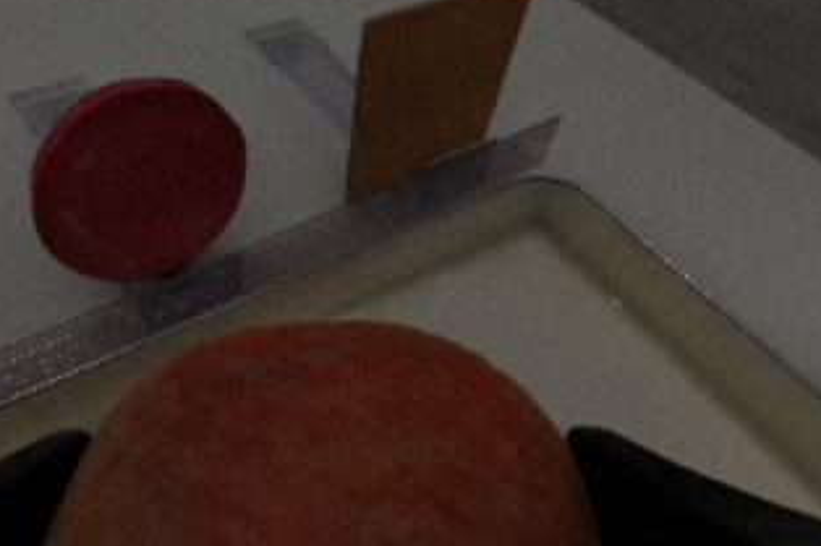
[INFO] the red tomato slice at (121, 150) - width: 77 millimeters
